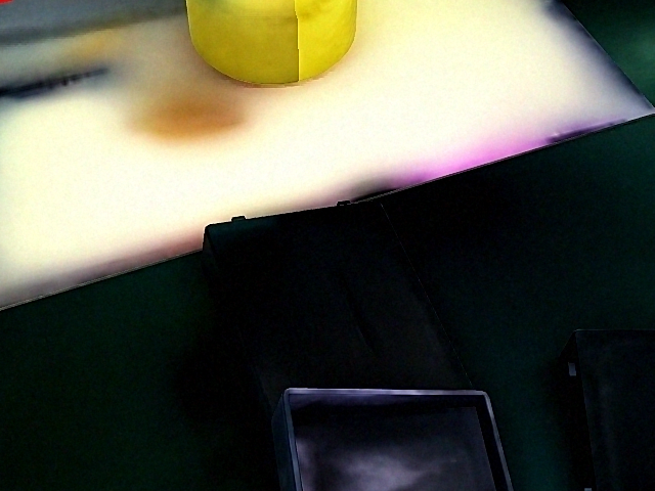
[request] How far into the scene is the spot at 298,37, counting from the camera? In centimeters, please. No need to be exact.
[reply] 33 centimetres
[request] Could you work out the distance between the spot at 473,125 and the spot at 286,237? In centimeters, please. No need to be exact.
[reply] 9 centimetres
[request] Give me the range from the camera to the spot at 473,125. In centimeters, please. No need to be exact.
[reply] 34 centimetres
